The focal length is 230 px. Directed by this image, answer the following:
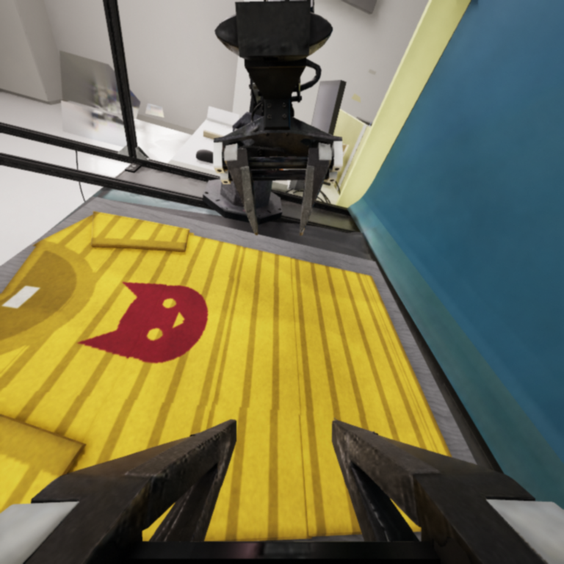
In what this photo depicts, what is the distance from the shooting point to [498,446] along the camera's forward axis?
304 mm

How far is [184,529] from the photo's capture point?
0.077 meters

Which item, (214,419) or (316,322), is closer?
(214,419)

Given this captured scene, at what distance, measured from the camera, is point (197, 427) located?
170 millimetres

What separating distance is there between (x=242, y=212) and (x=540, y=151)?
524 millimetres

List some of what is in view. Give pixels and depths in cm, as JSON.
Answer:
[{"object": "board", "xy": [337, 258], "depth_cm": 40.2}, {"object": "monitor", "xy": [330, 91], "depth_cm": 92.6}]

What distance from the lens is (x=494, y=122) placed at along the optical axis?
15.95 inches

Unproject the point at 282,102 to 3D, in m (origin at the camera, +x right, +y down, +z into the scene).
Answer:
(0.000, -0.192, 0.243)

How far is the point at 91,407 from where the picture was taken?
0.161m

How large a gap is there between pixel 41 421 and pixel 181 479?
15.6 cm

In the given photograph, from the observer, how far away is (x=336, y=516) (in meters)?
0.156

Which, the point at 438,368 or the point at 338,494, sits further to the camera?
the point at 438,368

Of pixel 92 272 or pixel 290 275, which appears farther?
pixel 290 275

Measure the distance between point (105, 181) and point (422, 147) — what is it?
2.517ft

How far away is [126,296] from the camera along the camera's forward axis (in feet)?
0.759

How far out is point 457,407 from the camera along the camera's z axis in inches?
14.52

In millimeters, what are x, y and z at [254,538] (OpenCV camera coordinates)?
(-17, 157, 138)

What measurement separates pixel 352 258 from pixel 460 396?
0.901 feet
